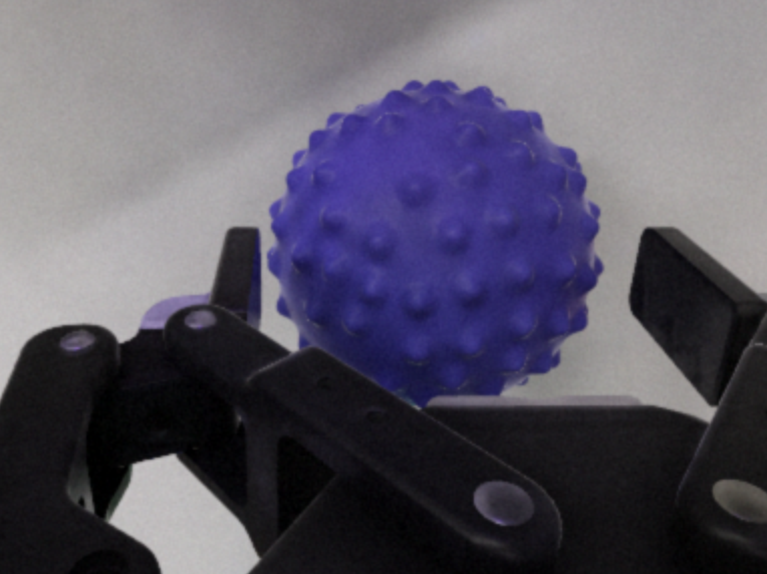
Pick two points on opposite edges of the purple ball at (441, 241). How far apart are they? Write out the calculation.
Physical size ≈ 7.8 cm
Edge pixels: (293, 167), (588, 315)
Size in the image = sqrt((588 - 293)^2 + (315 - 167)^2) = 330 px
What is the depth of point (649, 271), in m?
0.155
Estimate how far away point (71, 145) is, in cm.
22.1
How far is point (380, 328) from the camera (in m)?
0.156
